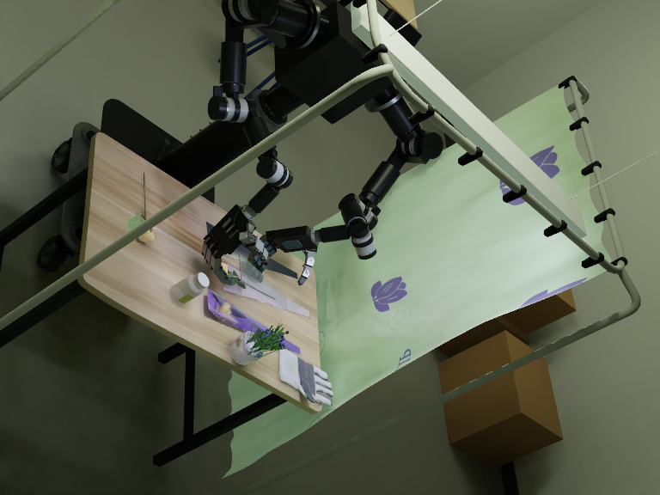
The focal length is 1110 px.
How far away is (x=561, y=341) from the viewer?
323.0cm

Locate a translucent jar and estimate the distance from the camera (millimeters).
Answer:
(190, 291), 3270 millimeters

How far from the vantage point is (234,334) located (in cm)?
346.7

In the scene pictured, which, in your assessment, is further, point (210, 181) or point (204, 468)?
point (204, 468)

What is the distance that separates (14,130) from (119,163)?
102.6 cm

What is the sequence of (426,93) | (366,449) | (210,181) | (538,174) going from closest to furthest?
(210,181) < (426,93) < (538,174) < (366,449)

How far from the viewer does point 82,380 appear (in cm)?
392.3

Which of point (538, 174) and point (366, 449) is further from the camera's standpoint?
point (366, 449)

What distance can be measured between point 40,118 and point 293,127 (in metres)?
2.222

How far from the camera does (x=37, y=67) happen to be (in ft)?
11.394

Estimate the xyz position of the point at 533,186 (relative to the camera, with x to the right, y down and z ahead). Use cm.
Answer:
(55.8, -16.9, 303.5)

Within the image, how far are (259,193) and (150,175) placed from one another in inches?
15.72

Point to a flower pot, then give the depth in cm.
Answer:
(255, 343), 339.0 cm

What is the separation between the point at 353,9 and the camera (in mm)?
2673

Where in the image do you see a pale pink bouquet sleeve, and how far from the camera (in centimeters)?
(271, 292), 368.2 centimeters

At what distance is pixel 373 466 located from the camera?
16.734 feet

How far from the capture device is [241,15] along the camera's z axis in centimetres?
334.6

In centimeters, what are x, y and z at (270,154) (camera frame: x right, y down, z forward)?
(-18.1, -28.2, 334.5)

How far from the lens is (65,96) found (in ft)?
15.060

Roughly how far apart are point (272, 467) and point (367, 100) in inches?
65.08
